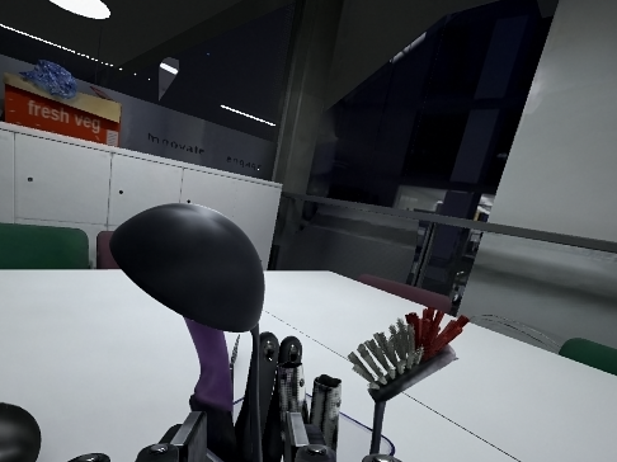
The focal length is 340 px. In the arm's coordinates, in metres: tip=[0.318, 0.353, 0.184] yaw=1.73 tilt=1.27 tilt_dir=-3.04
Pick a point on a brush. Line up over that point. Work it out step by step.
Brush: at (422, 363)
Going straight down, the gripper lands: below the image
Error right in the image: about 0.111 m
Error up in the image: about 0.075 m
Image right, in the arm's axes = (cos(yaw), sin(yaw)) = (cos(1.73), sin(1.73)) = (-0.159, 0.987)
Image up, in the arm's axes = (-sin(yaw), cos(yaw)) = (-0.987, -0.159)
Move = error right * image right + error up * image up = 0.111 * (-0.159, 0.987) + 0.075 * (-0.987, -0.159) = (-0.092, 0.098) m
Target = tip + move = (0.318, 0.353) + (-0.092, 0.098) = (0.226, 0.451) m
Distance to move = sqrt((-0.092)^2 + 0.098^2) = 0.134 m
Already lined up (within 0.02 m)? 0.134 >= 0.02, so no
